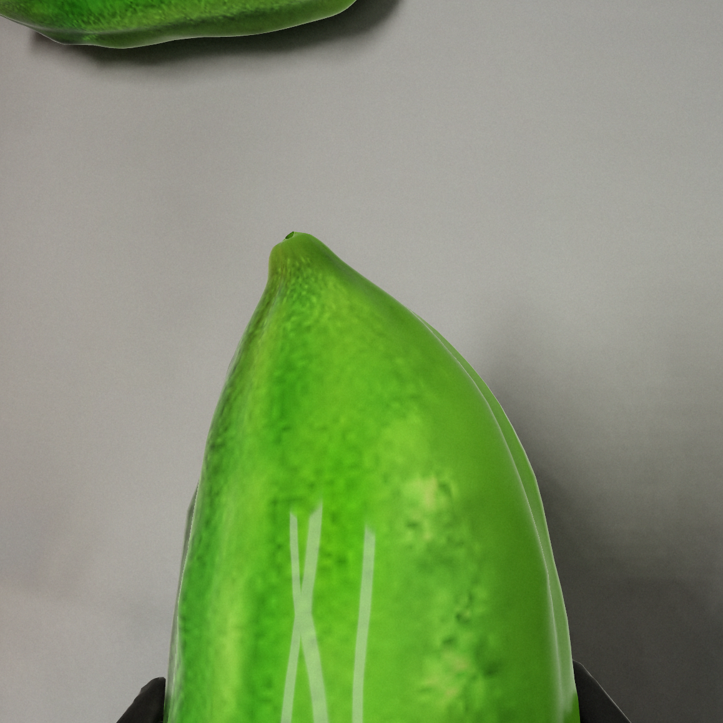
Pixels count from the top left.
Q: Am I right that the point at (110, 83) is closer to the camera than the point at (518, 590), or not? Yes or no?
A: no
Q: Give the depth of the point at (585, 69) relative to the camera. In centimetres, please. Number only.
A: 19.0
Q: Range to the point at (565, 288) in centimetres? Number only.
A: 19.2
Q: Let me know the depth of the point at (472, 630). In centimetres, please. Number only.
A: 6.3
